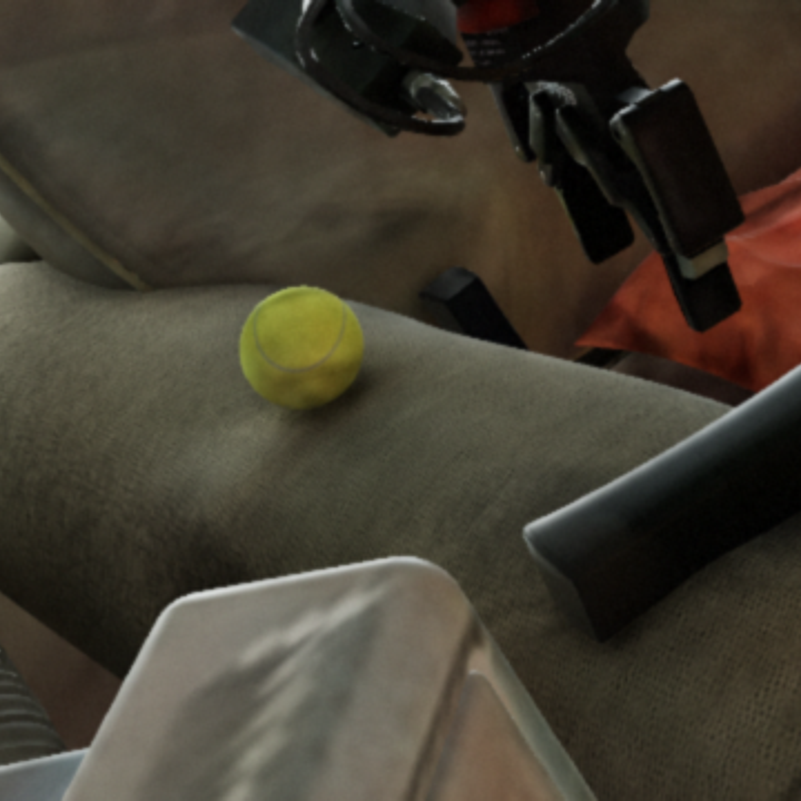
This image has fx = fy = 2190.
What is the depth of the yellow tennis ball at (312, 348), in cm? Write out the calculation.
Physical span ≈ 6.3 cm
Edges: (240, 348), (362, 348)
Span in pixels = 362 - 240 = 122 px
Depth = focal length · physical span / span in pixels = 2190 · 6.3 / 122 = 113.1 cm
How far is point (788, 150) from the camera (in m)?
1.523
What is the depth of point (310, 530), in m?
1.077
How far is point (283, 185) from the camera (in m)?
1.383
